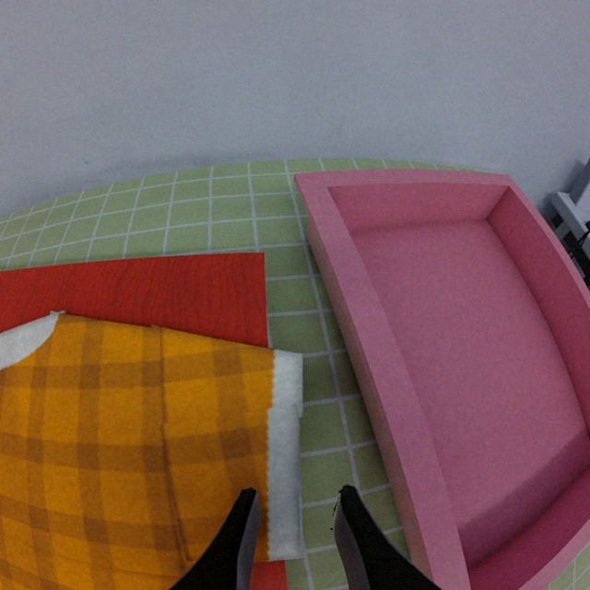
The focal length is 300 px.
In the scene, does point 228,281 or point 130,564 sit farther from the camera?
point 228,281

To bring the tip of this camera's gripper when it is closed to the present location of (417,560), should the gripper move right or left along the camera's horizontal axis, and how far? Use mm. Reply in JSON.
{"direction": "right", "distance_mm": 86}

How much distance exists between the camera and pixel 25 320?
14.4 centimetres

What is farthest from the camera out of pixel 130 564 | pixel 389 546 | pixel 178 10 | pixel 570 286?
pixel 570 286

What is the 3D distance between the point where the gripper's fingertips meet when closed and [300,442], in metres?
0.11

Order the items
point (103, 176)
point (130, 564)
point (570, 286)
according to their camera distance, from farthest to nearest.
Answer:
point (103, 176)
point (570, 286)
point (130, 564)

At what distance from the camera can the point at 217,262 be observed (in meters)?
0.18

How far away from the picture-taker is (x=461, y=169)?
0.40 metres

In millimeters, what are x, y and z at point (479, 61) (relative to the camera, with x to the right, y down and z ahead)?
(242, -306, 252)

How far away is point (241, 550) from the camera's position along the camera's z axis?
65 mm

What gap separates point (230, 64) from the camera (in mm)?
244

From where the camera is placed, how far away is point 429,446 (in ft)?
0.46

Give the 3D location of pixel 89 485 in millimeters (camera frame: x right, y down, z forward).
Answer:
(-102, 95, 102)

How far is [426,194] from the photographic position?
270mm

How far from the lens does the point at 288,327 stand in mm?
244

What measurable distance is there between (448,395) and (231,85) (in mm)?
374

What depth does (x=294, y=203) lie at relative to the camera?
317 millimetres

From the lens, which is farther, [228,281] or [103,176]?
[103,176]

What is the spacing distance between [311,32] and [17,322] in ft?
1.20

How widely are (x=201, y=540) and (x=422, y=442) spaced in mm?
124

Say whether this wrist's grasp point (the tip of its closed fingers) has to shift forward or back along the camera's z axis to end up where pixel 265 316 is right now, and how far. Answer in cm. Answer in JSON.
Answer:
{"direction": "forward", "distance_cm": 6.8}

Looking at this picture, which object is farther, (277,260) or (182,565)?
(277,260)

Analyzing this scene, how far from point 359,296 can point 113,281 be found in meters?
0.16

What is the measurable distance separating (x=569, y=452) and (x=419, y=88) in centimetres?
46.0

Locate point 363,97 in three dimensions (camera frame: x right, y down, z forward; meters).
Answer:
(0.084, -0.243, 0.305)

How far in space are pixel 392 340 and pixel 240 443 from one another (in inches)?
4.09

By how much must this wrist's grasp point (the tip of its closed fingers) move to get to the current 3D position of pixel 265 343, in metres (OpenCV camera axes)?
(-0.018, -0.053, 0.060)
